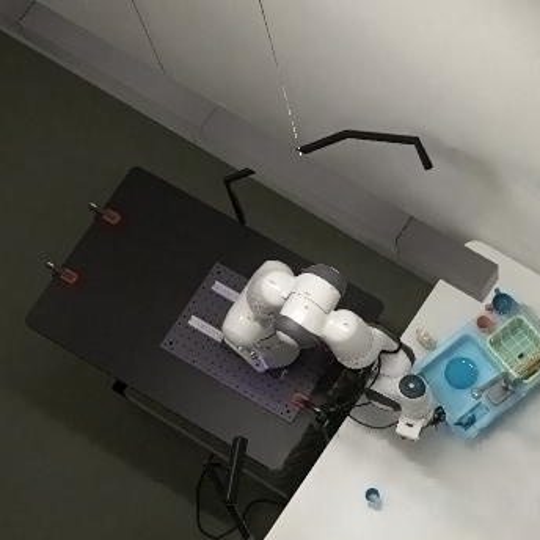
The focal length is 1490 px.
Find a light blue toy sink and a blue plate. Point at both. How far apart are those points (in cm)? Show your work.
Light blue toy sink: at (459, 399), depth ≈ 430.4 cm
Blue plate: at (467, 374), depth ≈ 432.0 cm
Difference in the image plane ≈ 7.7 cm
Depth difference = 432.0 - 430.4 = 1.6 cm
Distance = √(difference in the image plane² + depth difference²) = √(7.7² + 1.6²) = 7.9 cm
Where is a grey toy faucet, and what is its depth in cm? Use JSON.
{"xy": [498, 394], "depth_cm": 422.4}
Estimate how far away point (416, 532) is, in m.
4.237
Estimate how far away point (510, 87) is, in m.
3.467
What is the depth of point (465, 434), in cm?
421.2
